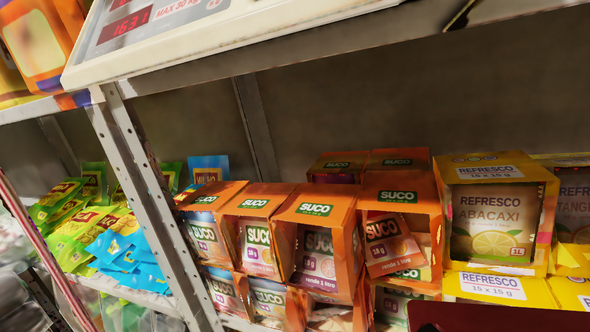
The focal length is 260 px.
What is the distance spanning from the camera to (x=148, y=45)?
19.2cm

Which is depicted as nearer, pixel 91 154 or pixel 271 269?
pixel 271 269

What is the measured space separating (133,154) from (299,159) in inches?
13.95

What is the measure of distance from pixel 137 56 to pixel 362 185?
27.6 cm

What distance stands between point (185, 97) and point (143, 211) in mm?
394

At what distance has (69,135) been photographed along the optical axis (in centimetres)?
100.9

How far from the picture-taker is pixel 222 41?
16.5 cm

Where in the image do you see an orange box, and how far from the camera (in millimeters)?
(206, 222), 380 millimeters

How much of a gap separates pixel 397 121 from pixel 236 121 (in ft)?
1.241

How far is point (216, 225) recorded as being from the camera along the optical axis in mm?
375

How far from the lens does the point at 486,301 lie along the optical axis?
0.877 ft

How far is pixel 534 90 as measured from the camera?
0.402 metres

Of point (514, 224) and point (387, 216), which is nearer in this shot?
point (514, 224)

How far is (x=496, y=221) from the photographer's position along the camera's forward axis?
28.8cm

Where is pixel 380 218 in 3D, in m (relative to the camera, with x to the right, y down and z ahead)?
(0.122, 0.074, 0.373)

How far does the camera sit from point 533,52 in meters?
0.385

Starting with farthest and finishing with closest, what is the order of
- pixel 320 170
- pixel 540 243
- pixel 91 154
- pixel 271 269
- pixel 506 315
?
1. pixel 91 154
2. pixel 320 170
3. pixel 271 269
4. pixel 540 243
5. pixel 506 315

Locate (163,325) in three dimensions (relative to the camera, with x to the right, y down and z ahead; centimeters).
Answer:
(-30.4, 37.0, 60.5)
